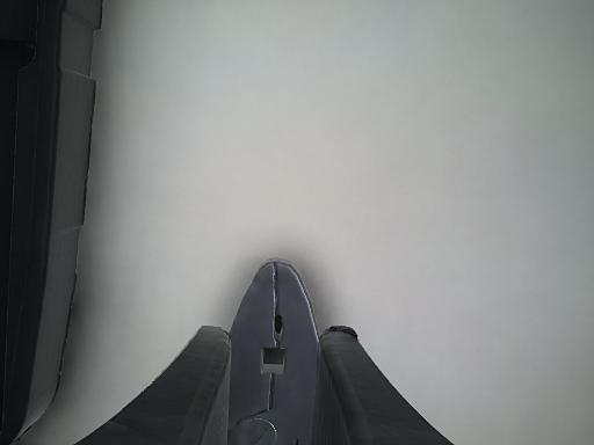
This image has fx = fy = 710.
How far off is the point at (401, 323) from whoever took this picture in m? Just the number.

0.188

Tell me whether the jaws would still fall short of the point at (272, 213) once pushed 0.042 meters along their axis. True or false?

true

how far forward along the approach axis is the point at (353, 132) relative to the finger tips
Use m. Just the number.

0.075

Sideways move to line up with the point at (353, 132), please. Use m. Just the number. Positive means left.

-0.019

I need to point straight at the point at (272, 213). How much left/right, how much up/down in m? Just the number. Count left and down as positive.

+0.002, -0.005

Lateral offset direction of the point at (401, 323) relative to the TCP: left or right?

right

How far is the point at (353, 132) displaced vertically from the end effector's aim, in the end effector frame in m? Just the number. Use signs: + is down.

-0.025

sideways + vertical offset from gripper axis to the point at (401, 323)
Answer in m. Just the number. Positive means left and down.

-0.032, +0.023

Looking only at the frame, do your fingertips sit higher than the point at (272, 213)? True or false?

false

